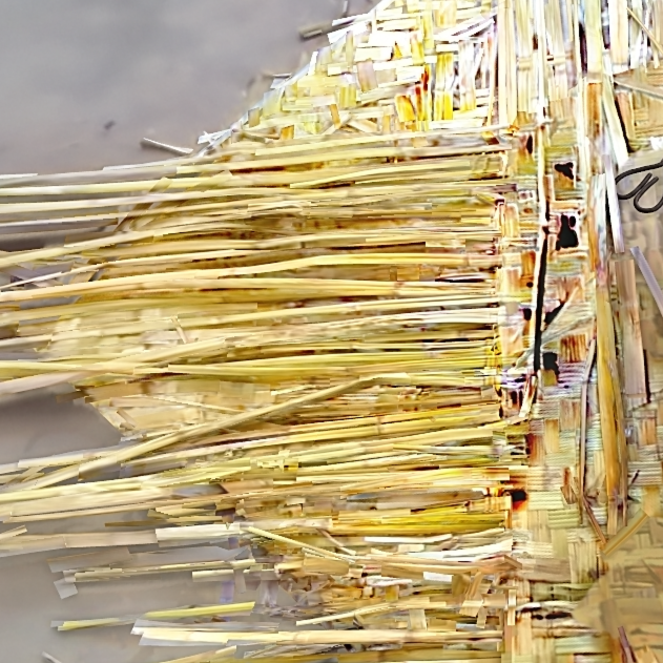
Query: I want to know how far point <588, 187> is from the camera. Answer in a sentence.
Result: Measured from the camera, point <588, 187> is 7.3 ft away.
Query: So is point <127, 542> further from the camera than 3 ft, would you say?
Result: yes
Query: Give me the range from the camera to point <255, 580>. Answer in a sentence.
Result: Point <255, 580> is at a depth of 6.7 ft.
